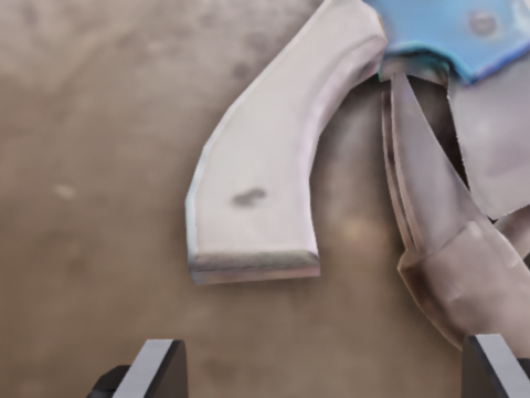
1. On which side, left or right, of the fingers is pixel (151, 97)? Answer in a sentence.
Relative to the end effector, pixel (151, 97) falls on the left.
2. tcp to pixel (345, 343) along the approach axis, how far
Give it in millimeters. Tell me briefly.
The approach-axis offset between the TCP and pixel (345, 343) is 91mm.
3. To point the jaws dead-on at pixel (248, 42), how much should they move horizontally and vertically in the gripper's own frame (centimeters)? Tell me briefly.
Move 2.4cm left and 6.6cm up.
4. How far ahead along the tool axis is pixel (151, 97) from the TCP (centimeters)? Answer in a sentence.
The remaining forward travel before the fingers are even with pixel (151, 97) is 11.0cm.
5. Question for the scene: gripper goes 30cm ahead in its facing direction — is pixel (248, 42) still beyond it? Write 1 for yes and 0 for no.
0
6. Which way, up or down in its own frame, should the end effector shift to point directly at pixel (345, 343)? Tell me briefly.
Move the gripper down.
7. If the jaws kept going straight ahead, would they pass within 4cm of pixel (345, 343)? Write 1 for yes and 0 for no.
1
